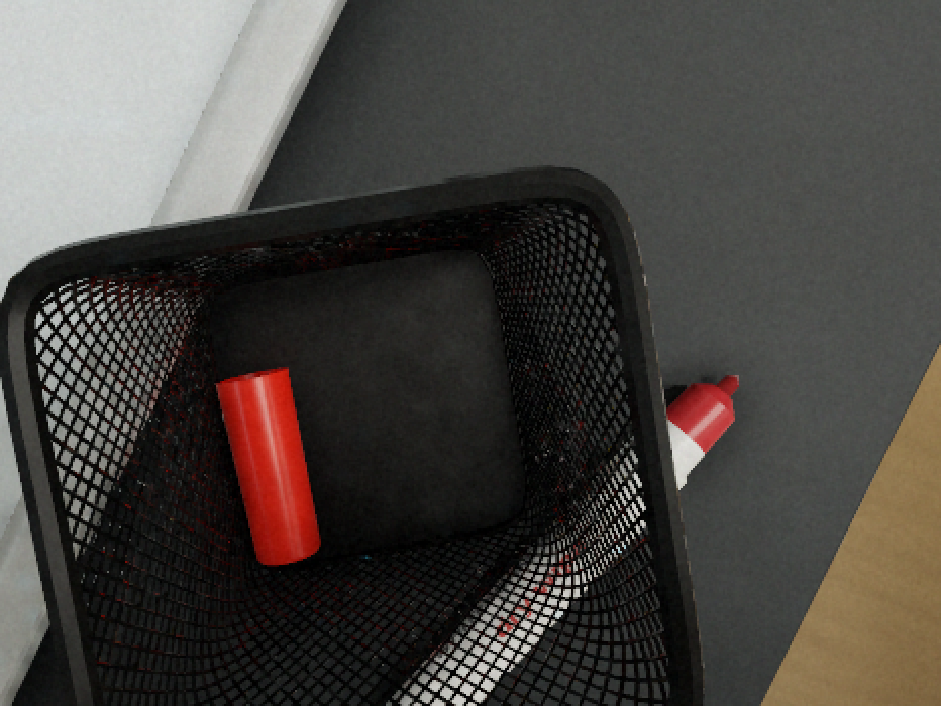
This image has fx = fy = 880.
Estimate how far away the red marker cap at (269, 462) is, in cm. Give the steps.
Real size ~ 4.6 cm
Opposite edges: (251, 373), (289, 562)
Apparent size = sqrt((289 - 251)**2 + (562 - 373)**2) = 193 px
Distance = focal length * real size / apparent size = 880 * 4.6 / 193 = 21.0 cm
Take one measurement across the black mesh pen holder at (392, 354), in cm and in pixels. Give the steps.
Real size ~ 8.2 cm
Opposite edges: (38, 565), (674, 460)
Apparent size = sqrt((674 - 38)**2 + (565 - 460)**2) = 645 px
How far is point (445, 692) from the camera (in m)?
0.208
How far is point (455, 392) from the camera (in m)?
0.217
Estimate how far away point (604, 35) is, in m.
0.217
